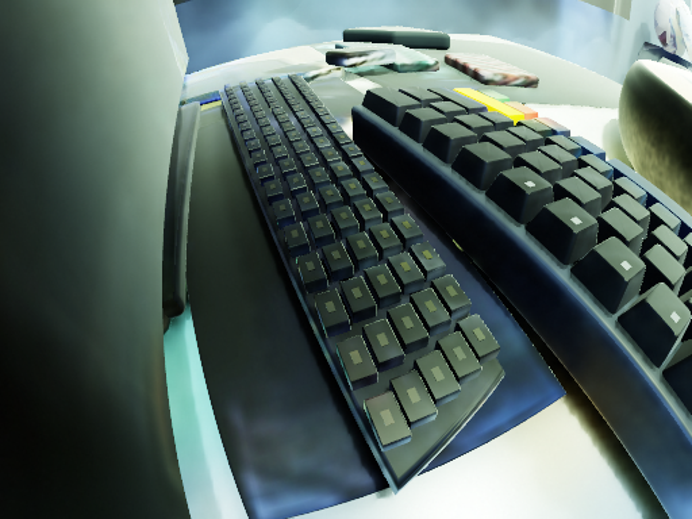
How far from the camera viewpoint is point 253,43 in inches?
19.45

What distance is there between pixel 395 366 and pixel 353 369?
10 millimetres

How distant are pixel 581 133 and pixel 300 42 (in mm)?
516

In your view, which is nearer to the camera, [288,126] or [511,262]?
[511,262]

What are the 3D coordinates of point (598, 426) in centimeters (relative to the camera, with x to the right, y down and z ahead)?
(7.4, 4.9, 7.1)

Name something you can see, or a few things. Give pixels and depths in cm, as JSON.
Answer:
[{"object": "black keyboard", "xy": [448, 357], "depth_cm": 6.9}, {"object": "small keyboard", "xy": [592, 285], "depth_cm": 7.0}, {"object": "patterned pouch", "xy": [487, 75], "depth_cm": 26.8}]

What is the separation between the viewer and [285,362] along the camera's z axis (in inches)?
3.71

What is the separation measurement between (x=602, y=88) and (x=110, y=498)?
52.0cm

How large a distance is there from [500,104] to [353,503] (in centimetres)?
18.9

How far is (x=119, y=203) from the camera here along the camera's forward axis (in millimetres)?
65

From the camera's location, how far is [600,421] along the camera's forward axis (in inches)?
2.82

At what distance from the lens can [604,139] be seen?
199mm

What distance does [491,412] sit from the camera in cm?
7.7

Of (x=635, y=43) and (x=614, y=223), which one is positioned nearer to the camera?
(x=614, y=223)

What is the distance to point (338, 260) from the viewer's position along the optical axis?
93 mm

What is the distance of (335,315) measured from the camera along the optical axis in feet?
0.262

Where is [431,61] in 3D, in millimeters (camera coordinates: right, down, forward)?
(90, -208, 304)

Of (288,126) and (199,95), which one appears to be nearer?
(288,126)
